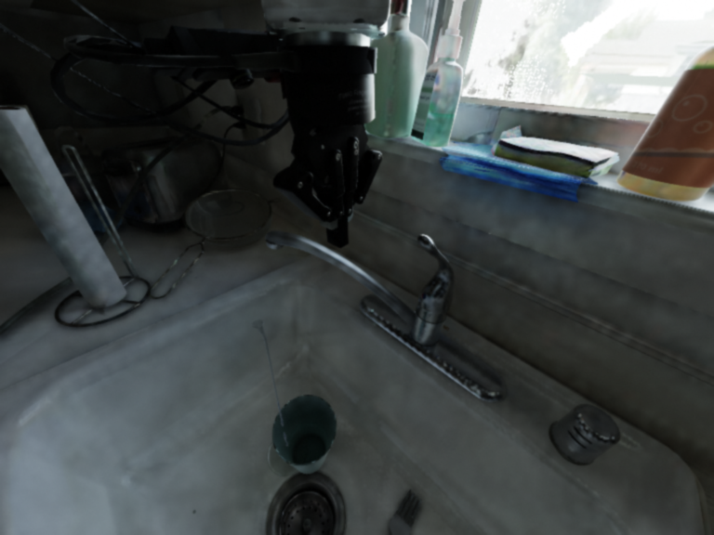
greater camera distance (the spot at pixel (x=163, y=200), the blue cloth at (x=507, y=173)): The spot at pixel (x=163, y=200).
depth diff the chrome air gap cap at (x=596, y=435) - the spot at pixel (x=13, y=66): -669mm.
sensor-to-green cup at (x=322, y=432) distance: 449mm.
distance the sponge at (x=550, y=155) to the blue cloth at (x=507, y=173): 54mm.
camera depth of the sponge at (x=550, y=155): 310mm.
